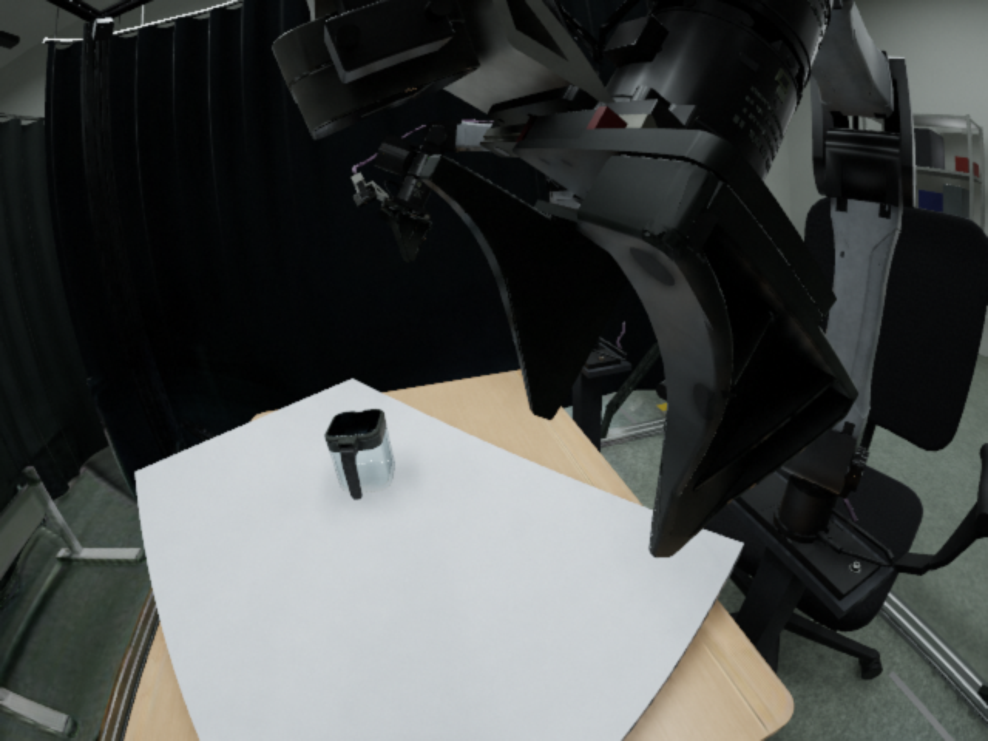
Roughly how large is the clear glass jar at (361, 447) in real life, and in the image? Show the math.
Real size ≈ 11.4 cm
Edge pixels: (349, 410), (375, 490)
Apparent size = √((375 - 349)² + (490 - 410)²) = 84 px
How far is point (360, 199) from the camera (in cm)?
76.8
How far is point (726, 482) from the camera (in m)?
0.117
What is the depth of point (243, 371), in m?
1.724
